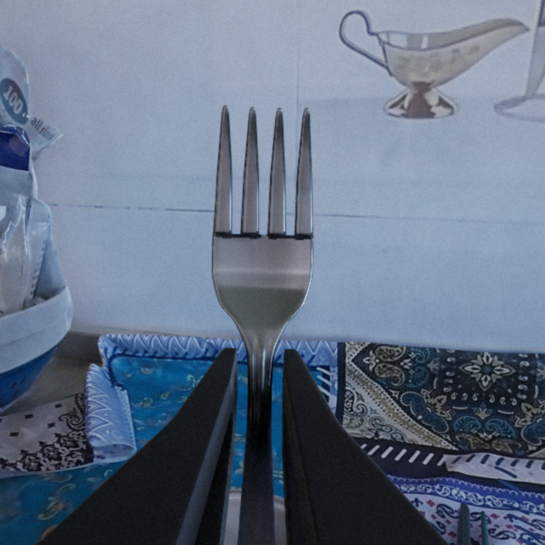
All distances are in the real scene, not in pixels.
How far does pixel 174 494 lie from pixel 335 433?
0.089ft

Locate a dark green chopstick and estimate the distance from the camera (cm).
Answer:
(464,514), 28.2 cm

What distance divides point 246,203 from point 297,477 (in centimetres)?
6.5

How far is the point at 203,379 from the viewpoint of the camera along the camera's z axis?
0.091m

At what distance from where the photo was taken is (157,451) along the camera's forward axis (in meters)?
0.067

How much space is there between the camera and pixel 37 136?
0.395 meters

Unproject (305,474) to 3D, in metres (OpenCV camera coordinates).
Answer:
(0.005, 0.028, 0.063)

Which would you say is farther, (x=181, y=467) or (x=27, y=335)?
(x=27, y=335)

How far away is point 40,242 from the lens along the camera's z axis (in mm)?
374

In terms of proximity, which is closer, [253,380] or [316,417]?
[316,417]

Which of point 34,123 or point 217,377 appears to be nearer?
point 217,377

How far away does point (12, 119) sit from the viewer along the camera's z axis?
0.407m

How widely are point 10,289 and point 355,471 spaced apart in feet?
1.200

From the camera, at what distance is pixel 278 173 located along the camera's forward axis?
110mm

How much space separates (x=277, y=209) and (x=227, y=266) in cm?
1.9

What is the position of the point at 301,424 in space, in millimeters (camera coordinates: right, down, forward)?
(5, 25, 75)

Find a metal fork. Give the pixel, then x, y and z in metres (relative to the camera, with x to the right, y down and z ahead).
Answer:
[242, 281], at (-0.008, 0.002, 0.114)

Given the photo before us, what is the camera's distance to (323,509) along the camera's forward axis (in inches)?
2.20

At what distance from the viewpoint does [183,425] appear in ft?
0.242
